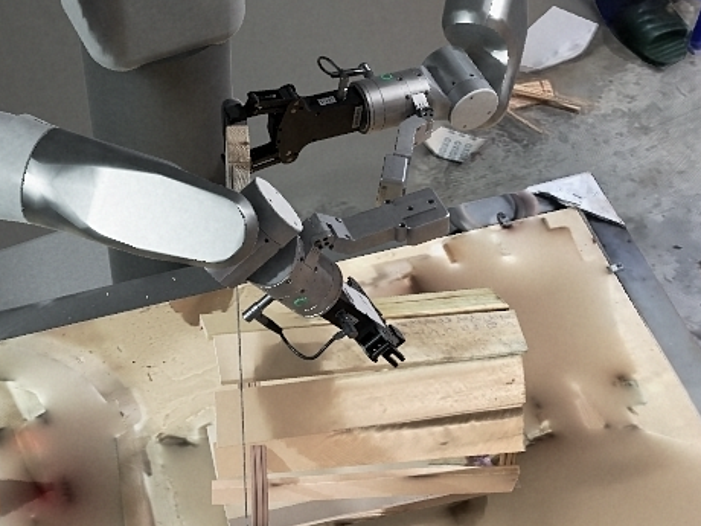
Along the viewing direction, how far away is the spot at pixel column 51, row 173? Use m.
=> Around 1.18 m.
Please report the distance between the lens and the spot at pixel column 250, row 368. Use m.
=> Somewhere near 1.38 m.
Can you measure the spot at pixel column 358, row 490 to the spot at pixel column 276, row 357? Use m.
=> Roughly 0.16 m in a straight line.
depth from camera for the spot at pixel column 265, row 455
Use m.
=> Roughly 1.37 m.
